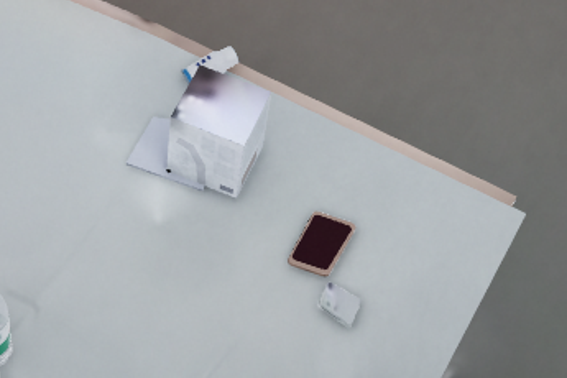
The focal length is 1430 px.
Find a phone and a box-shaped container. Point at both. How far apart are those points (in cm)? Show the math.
Phone: at (319, 255), depth ~ 250.8 cm
Box-shaped container: at (232, 142), depth ~ 243.7 cm
Offset across the image ~ 25.2 cm
Depth offset = 250.8 - 243.7 = 7.1 cm
Total distance = sqrt(offset across the image**2 + depth offset**2) = sqrt(25.2**2 + 7.1**2) = 26.2 cm
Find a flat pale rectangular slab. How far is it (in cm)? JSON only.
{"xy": [148, 153], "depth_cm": 259.9}
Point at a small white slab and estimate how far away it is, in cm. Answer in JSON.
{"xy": [347, 304], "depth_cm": 245.3}
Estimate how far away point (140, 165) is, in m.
2.581
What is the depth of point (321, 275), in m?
2.491
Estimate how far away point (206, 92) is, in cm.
249.0
